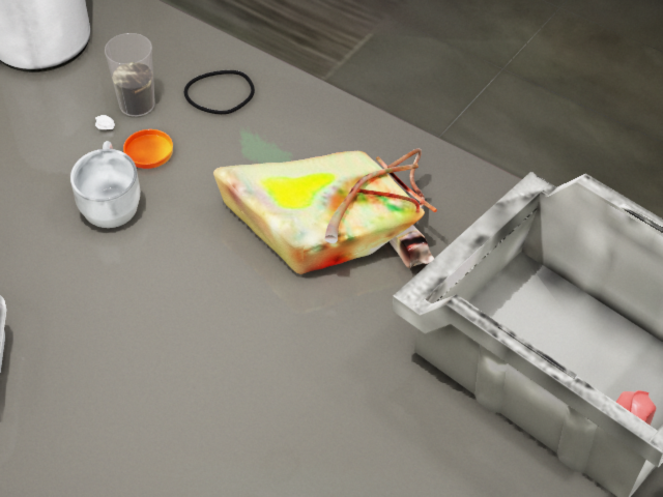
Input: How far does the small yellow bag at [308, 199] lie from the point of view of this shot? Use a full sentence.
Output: Measured from the camera, the small yellow bag at [308, 199] is 1.62 m away.
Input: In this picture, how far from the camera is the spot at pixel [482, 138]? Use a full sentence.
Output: The spot at pixel [482, 138] is at a depth of 3.08 m.
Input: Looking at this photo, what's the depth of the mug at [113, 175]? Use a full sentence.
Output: The mug at [113, 175] lies at roughly 1.71 m from the camera.
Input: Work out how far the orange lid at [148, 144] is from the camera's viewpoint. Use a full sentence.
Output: The distance from the camera to the orange lid at [148, 144] is 1.78 m.
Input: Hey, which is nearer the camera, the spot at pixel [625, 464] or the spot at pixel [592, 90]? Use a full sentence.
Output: Between the spot at pixel [625, 464] and the spot at pixel [592, 90], the one more in the foreground is the spot at pixel [625, 464].
